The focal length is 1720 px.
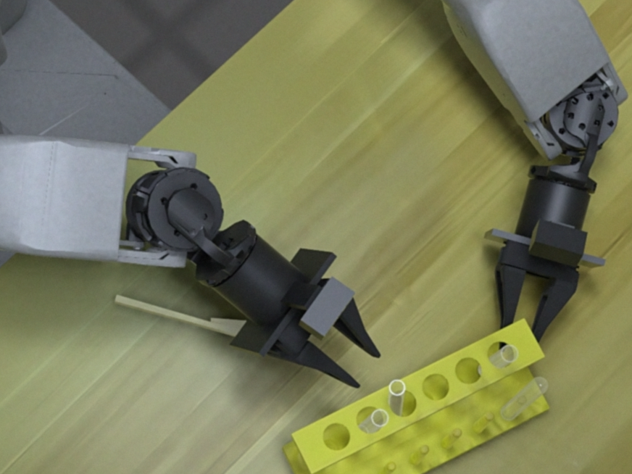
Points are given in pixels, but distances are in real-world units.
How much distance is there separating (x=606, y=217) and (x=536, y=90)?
7.81 inches

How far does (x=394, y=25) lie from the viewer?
1.642 metres

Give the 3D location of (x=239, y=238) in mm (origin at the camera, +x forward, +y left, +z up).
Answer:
(1372, 61, -1)

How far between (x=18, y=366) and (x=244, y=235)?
0.960ft

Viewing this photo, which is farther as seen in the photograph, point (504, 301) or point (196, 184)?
point (504, 301)

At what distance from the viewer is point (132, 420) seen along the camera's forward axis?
5.025 ft

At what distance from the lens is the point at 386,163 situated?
5.274ft

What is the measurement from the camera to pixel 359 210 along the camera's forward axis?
1.594 metres

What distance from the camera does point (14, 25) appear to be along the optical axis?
2.137 meters

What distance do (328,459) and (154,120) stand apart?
780 mm

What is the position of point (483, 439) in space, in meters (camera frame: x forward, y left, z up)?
(1.537, -0.150, -0.182)

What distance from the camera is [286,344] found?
1378 millimetres

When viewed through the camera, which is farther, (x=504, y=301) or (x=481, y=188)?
(x=481, y=188)

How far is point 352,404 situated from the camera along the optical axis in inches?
57.42

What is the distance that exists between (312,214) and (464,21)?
252mm

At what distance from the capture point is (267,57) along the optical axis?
1.624 metres

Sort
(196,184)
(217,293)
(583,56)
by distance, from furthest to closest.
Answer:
(217,293)
(583,56)
(196,184)
